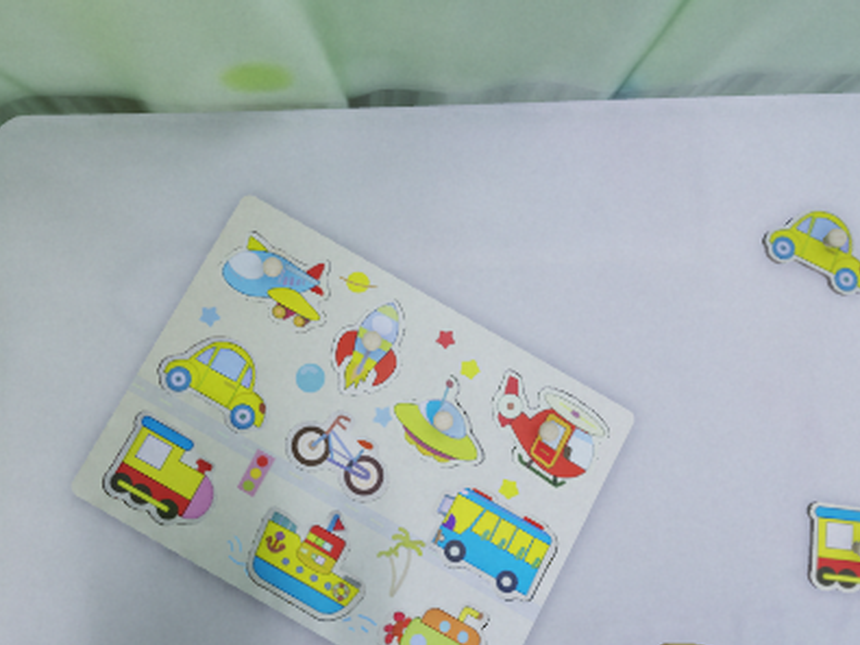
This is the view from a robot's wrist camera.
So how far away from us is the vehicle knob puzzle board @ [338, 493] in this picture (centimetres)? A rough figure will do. about 35 centimetres
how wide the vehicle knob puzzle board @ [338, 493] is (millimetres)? about 298 millimetres
